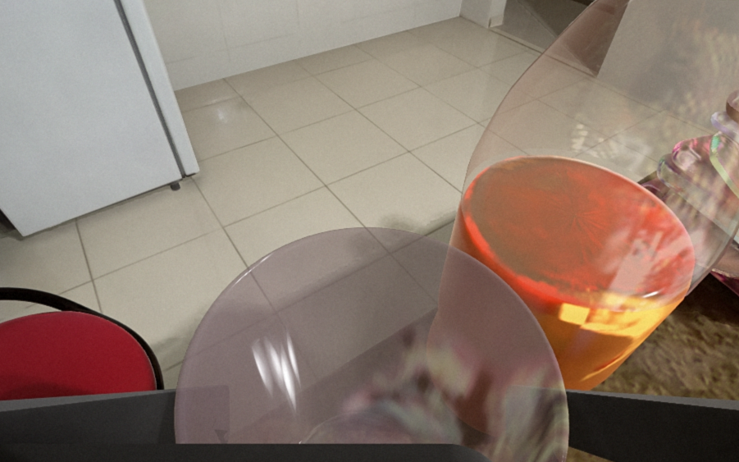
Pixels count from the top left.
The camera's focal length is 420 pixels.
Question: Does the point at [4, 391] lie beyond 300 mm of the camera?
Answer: Yes

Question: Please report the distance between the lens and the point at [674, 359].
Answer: 259 mm

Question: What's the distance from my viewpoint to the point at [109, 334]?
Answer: 610 mm

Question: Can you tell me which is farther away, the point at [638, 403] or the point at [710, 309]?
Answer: The point at [710, 309]

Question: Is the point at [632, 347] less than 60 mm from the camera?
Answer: No

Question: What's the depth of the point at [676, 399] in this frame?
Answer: 64 mm

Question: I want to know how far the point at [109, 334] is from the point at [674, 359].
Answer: 666 mm

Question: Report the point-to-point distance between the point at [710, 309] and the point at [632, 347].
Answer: 191 mm

